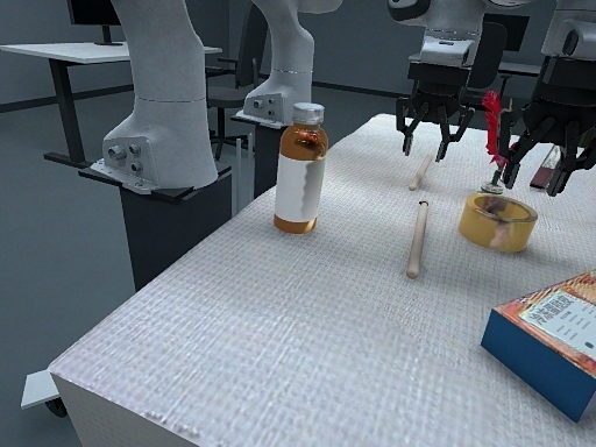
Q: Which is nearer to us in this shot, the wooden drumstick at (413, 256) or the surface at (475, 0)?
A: wooden drumstick at (413, 256)
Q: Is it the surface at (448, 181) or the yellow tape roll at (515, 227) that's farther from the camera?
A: surface at (448, 181)
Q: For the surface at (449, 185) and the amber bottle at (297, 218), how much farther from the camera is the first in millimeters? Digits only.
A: 233
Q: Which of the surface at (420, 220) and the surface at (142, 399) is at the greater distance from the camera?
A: surface at (420, 220)
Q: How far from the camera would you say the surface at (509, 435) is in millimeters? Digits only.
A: 293
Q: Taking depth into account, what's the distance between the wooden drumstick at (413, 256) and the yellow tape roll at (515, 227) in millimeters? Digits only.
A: 157
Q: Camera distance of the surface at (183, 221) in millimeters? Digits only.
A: 636
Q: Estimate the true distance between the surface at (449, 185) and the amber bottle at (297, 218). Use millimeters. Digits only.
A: 388
